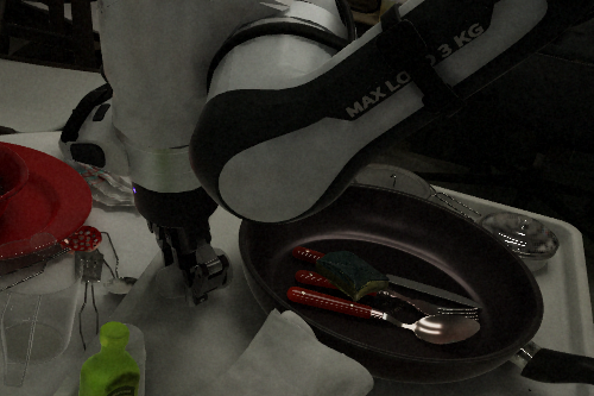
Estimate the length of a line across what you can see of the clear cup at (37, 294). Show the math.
Physical span ≈ 11.0 cm
Edge pixels: (30, 239), (46, 362)
Span in the image = √((46 - 30)² + (362 - 239)²) = 124 px
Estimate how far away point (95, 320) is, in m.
0.758
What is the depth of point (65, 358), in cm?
71.0
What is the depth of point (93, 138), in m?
0.615
